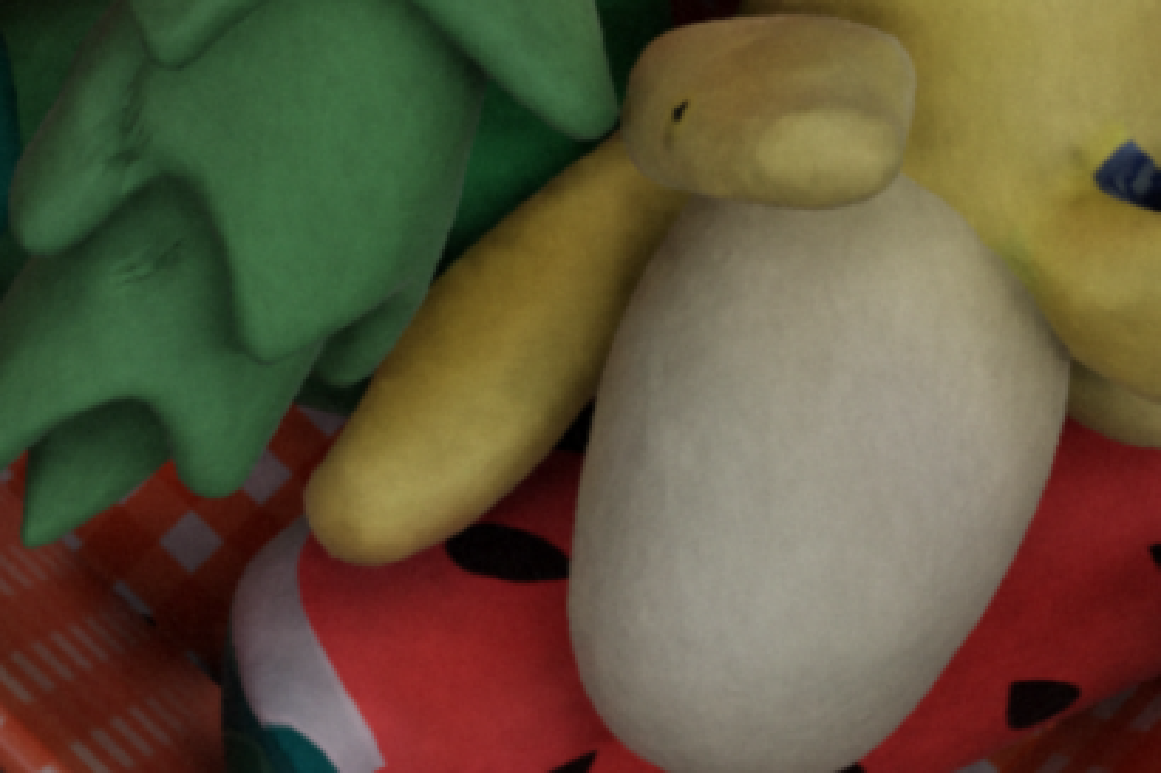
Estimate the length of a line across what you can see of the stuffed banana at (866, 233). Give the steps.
Physical size ≈ 5.5 cm
Opposite edges: (657, 36), (1064, 420)
Size in the image = sqrt((1064 - 657)^2 + (420 - 36)^2) = 560 px
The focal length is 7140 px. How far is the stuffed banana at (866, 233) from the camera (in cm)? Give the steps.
Distance = focal length * physical size / size in the image = 7140 * 5.5 / 560 = 70.1 cm
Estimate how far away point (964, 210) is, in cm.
67.5
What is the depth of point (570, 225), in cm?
69.5
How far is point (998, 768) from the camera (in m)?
0.756
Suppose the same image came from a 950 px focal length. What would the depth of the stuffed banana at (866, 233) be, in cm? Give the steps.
Distance = focal length * physical size / size in the image = 950 * 5.5 / 560 = 9.3 cm
